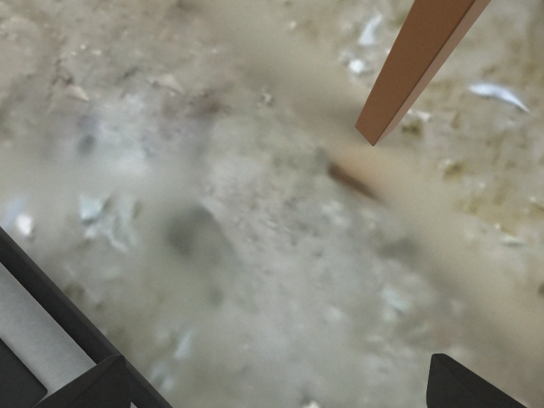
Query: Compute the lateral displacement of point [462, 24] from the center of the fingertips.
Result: right 0.169 m
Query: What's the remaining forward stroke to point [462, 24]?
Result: roughly 0.380 m
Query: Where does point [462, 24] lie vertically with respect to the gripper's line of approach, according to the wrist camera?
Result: up 0.066 m
